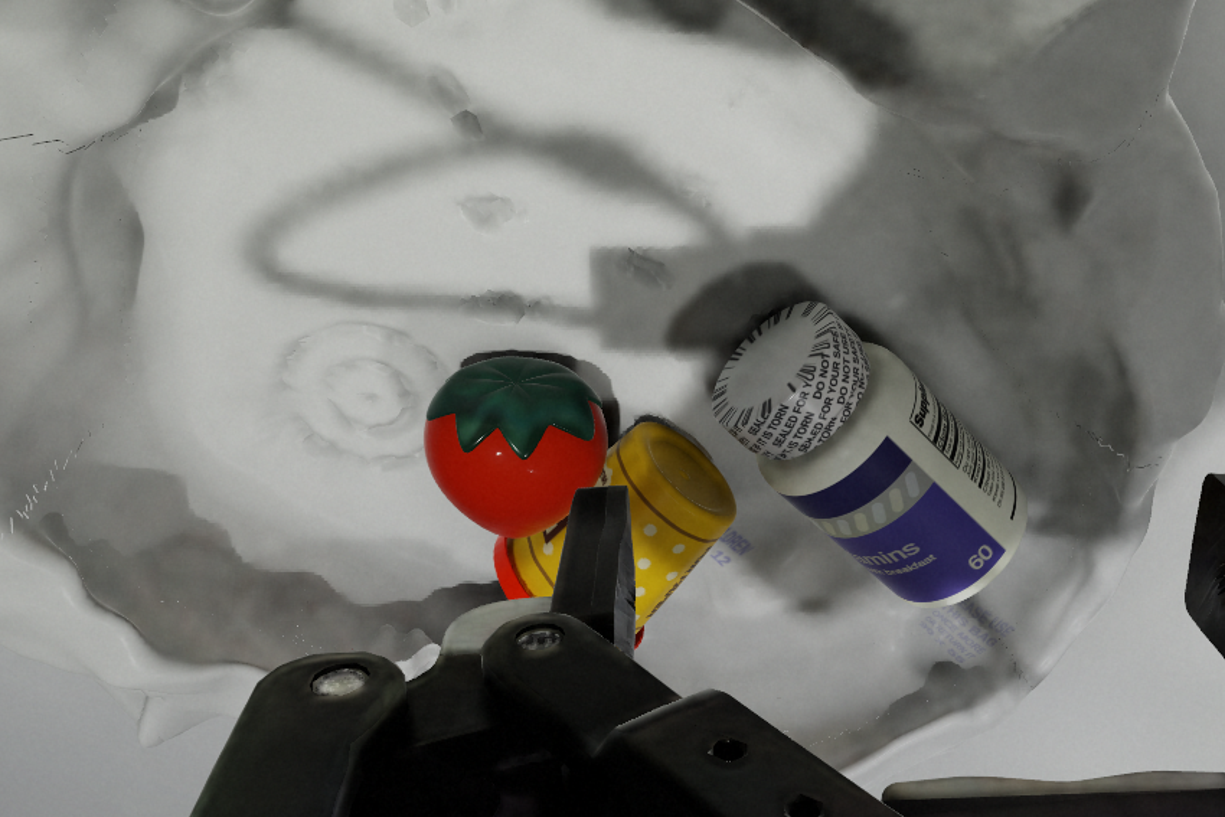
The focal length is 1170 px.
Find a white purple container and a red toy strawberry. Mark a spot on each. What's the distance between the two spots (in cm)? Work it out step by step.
White purple container: pixel (898, 441), depth ≈ 28.7 cm
Red toy strawberry: pixel (536, 451), depth ≈ 28.4 cm
Gap across the image ≈ 8.8 cm
Depth gap = 28.7 − 28.4 = 0.3 cm
Total distance = √(gap across the image² + depth gap²) = √(8.8² + 0.3²) = 8.8 cm
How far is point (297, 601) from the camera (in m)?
0.332
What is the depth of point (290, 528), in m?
0.340
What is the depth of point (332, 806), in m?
0.094
